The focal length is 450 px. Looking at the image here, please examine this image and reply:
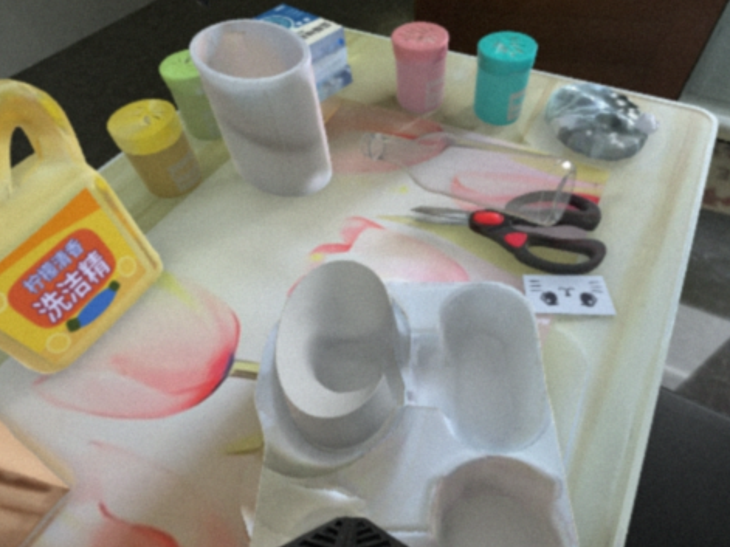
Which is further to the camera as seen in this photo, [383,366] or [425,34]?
[425,34]

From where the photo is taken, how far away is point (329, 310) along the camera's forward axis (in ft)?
1.028

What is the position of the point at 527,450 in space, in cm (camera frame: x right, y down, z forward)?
(9.9, 10.7, 25.9)

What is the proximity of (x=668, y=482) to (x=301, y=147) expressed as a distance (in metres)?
0.674

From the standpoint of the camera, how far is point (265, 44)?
1.518 ft

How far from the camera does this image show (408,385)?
331mm

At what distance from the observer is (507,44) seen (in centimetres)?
48.9

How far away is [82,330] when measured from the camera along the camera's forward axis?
0.375m

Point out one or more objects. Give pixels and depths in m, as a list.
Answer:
- white container (256, 67): 0.486 m
- yellow-lidded container (177, 163): 0.473 m
- clear bottle (504, 169): 0.385 m
- yellow detergent bottle (81, 254): 0.352 m

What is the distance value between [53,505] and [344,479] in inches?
8.05

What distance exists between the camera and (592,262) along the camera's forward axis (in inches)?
14.97

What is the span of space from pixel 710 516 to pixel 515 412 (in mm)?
514

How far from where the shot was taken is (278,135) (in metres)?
0.423

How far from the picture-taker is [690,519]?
1.885 feet

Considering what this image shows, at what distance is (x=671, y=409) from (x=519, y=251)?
0.502 m

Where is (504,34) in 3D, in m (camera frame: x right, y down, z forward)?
(0.157, -0.263, 0.502)

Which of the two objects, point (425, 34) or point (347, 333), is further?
point (425, 34)

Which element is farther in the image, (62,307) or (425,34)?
(425,34)
